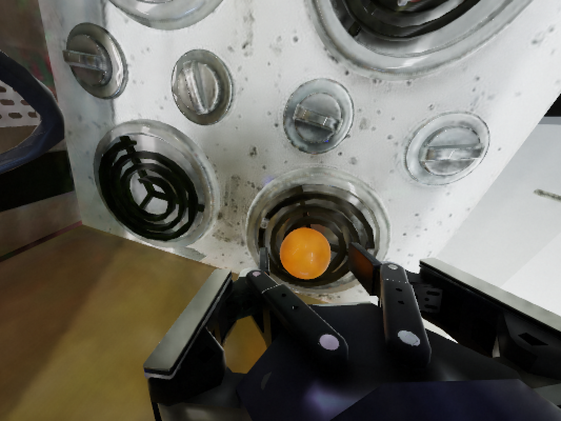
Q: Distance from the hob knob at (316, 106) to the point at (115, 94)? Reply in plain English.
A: The 3D distance between the point at (115, 94) and the hob knob at (316, 106) comes to 6.8 inches.
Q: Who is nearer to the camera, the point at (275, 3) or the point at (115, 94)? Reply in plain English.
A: Of the point at (275, 3) and the point at (115, 94), the lower depth value goes to the point at (275, 3).
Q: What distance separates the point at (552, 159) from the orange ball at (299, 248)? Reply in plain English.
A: The actual distance between the point at (552, 159) and the orange ball at (299, 248) is close to 36.6 inches.
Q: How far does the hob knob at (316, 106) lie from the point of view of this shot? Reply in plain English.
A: The camera sees the hob knob at (316, 106) at a depth of 6.0 inches.
